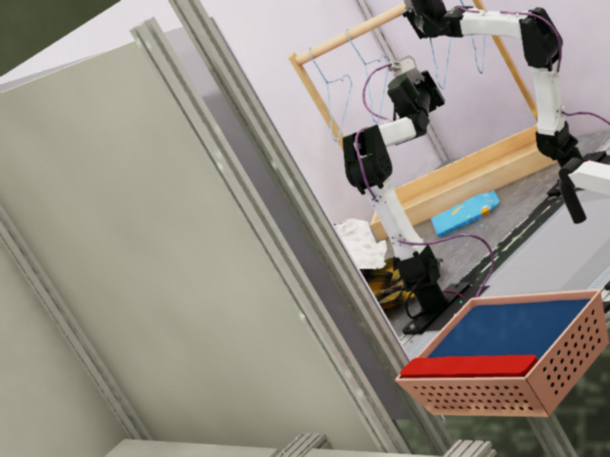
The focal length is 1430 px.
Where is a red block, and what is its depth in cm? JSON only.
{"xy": [468, 370], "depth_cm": 272.6}
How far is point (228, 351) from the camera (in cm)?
321.5
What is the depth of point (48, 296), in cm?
363.2
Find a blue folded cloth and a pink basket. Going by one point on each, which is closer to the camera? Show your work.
Blue folded cloth: pixel (474, 204), depth ≈ 391.4 cm
Pink basket: pixel (539, 381), depth ≈ 263.6 cm
Depths: 263.6 < 391.4
Closer: pink basket
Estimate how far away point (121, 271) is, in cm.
334.8
